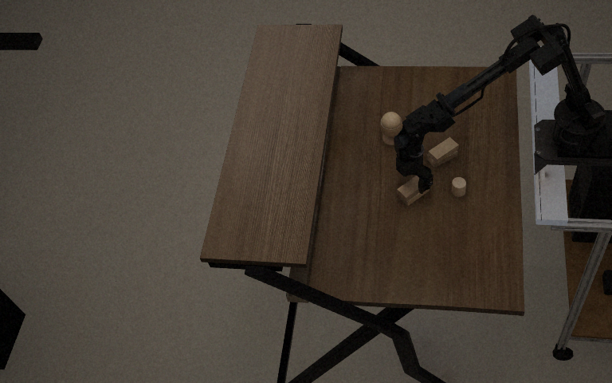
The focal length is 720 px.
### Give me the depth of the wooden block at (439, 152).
1.55 metres

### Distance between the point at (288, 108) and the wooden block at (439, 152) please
0.34 metres

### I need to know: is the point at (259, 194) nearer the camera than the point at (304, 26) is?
yes

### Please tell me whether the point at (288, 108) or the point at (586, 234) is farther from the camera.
the point at (586, 234)

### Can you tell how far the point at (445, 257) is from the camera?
1.43 metres

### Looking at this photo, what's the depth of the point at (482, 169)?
1.54 metres

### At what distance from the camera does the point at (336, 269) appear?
1.45 metres

